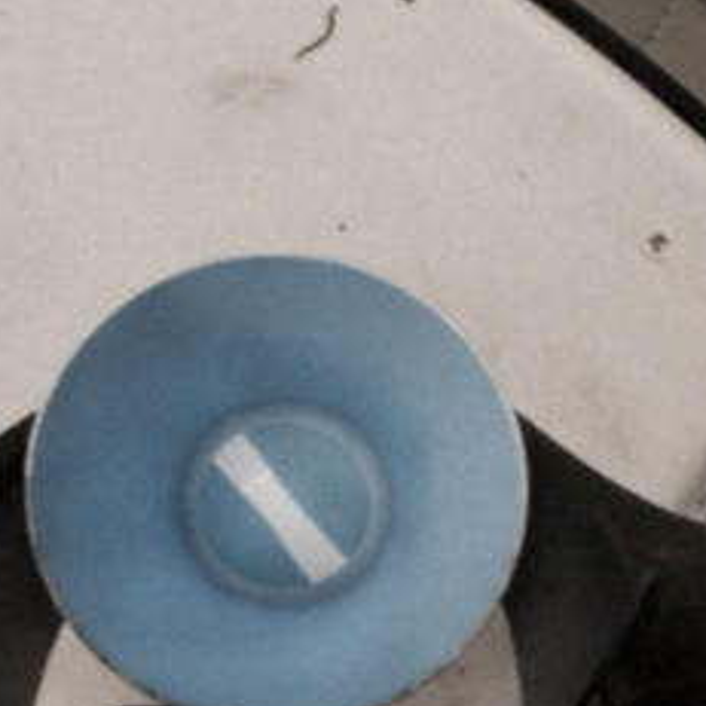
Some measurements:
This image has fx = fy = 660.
The depth at the light blue cup @ (191, 429) is 16 cm.
The depth at the point at (389, 618) is 12 cm.
The depth at the point at (368, 362) is 14 cm.
